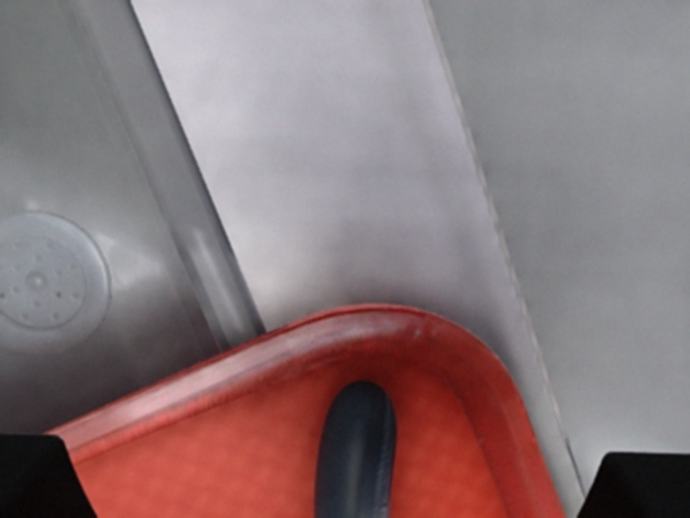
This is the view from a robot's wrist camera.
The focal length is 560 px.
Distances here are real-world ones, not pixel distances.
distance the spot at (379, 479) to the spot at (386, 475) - 0.3 centimetres
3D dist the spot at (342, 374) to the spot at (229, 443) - 4.5 centimetres
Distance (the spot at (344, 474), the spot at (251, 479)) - 4.1 centimetres
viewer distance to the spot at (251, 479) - 19.4 centimetres
